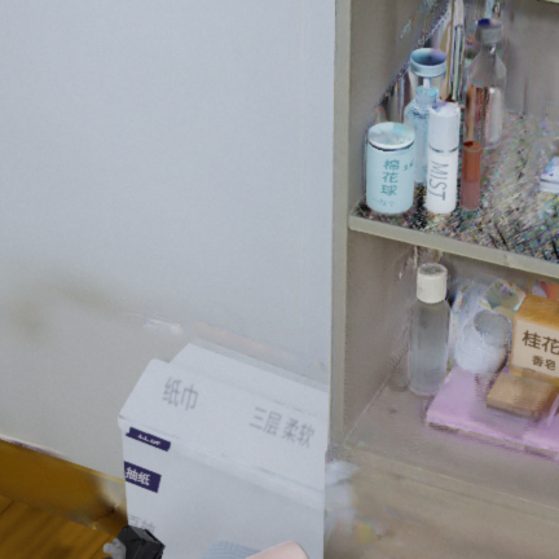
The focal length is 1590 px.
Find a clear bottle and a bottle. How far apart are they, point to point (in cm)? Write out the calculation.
Clear bottle: pixel (480, 83), depth ≈ 175.9 cm
Bottle: pixel (425, 369), depth ≈ 190.8 cm
Difference across the image ≈ 33.0 cm
Depth difference = 190.8 - 175.9 = 14.9 cm
Straight-line distance = sqrt(difference across the image^2 + depth difference^2) = sqrt(33.0^2 + 14.9^2) = 36.2 cm
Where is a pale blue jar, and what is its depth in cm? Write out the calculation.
Pixel: (382, 144)
Edges: (390, 121), (390, 216)
Apparent span = 216 - 121 = 95 px
Real span ≈ 9.9 cm
Depth = focal length * real span / apparent span = 1590 * 9.9 / 95 = 165.7 cm
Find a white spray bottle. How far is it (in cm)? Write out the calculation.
Pixel: (448, 117)
Edges: (439, 213), (445, 102)
Apparent span = sqrt((445 - 439)^2 + (213 - 102)^2) = 111 px
Real span ≈ 12.2 cm
Depth = focal length * real span / apparent span = 1590 * 12.2 / 111 = 174.8 cm
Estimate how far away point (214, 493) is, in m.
2.038
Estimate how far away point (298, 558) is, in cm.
147.3
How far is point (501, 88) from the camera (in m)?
1.770
